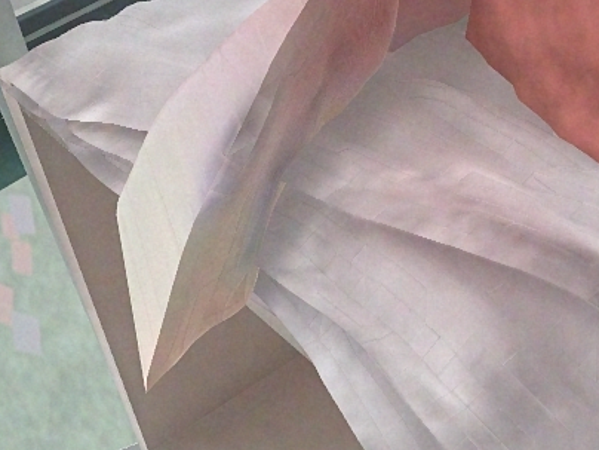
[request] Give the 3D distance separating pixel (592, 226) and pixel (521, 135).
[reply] 3.3 cm
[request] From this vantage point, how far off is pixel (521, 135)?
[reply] 21.4 cm
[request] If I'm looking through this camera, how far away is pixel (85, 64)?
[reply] 29.3 cm
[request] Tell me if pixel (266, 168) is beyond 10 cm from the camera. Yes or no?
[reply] yes
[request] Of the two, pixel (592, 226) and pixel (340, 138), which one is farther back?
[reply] pixel (340, 138)
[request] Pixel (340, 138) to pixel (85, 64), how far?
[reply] 10.9 cm
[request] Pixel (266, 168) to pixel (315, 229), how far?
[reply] 2.0 cm
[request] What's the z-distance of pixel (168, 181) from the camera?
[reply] 20.7 cm
